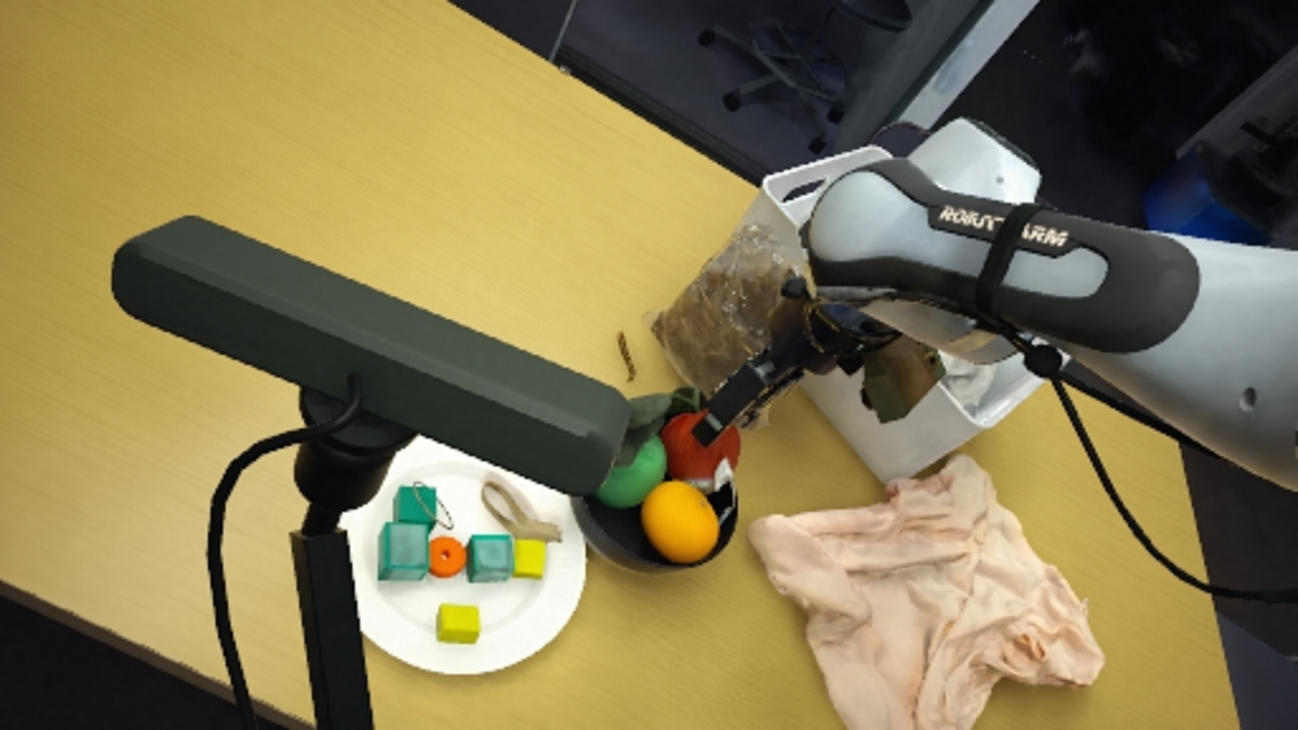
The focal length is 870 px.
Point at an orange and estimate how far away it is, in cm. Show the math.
Location: (665, 518)
Edge pixels: (679, 481), (679, 562)
Size in the image = 562 - 481 = 81 px
Real size ≈ 7.2 cm
Depth = focal length · real size / size in the image = 870 · 7.2 / 81 = 77.3 cm
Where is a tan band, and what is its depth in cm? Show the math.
Location: (546, 533)
Edge pixels: (482, 492), (553, 542)
Size in the image = √((553 - 482)² + (542 - 492)²) = 87 px
Real size ≈ 7.9 cm
Depth = focal length · real size / size in the image = 870 · 7.9 / 87 = 79.0 cm
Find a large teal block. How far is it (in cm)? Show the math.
Location: (394, 556)
Edge pixels: (404, 522), (404, 580)
Size in the image = 580 - 522 = 58 px
Real size ≈ 4.7 cm
Depth = focal length · real size / size in the image = 870 · 4.7 / 58 = 70.5 cm
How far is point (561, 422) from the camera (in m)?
0.28
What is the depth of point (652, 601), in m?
0.82
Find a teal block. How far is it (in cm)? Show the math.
Location: (490, 566)
Edge pixels: (466, 558), (514, 558)
Size in the image = 514 - 466 = 48 px
Real size ≈ 4.0 cm
Depth = focal length · real size / size in the image = 870 · 4.0 / 48 = 72.5 cm
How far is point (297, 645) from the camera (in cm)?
66.2
